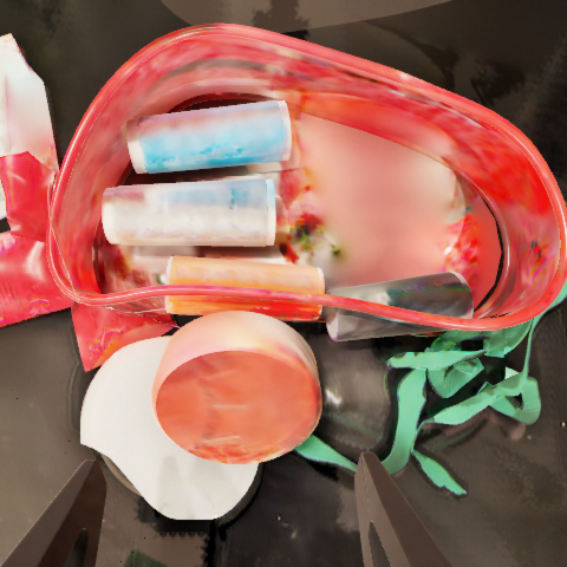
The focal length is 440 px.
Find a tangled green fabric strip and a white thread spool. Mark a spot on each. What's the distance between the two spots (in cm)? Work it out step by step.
Tangled green fabric strip: pixel (454, 362), depth ≈ 15.9 cm
White thread spool: pixel (242, 217), depth ≈ 14.0 cm
Offset in the image plane ≈ 9.1 cm
Depth offset = 15.9 − 14.0 = 1.9 cm
Distance = √(offset in the image plane² + depth offset²) = √(9.1² + 1.9²) = 9.3 cm
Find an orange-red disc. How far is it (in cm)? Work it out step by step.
Pixel: (229, 417)
Edge pixels: (151, 387), (319, 387)
Apparent size = 319 − 151 = 168 px
Actual size ≈ 4.9 cm
Distance = focal length × actual size / apparent size = 440 × 4.9 / 168 = 12.8 cm
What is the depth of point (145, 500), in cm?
16.4
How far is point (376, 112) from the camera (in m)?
0.160
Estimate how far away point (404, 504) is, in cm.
9.3
